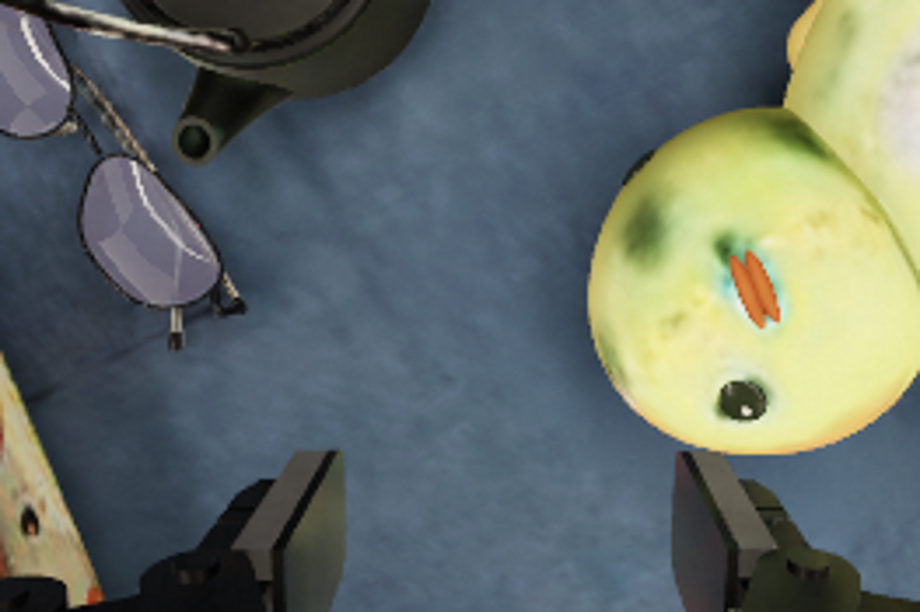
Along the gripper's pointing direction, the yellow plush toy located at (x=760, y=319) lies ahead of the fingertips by 3.1 inches.
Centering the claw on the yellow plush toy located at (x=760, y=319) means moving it 2.4 inches to the right and 0.5 inches up.
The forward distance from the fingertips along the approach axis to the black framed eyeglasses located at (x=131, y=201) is 6.2 inches.
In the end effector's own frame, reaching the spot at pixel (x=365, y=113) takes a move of 1.9 inches to the left, 2.4 inches up and 7.0 inches forward.
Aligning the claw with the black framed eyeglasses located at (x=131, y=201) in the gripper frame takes 4.7 inches to the left and 1.3 inches up.
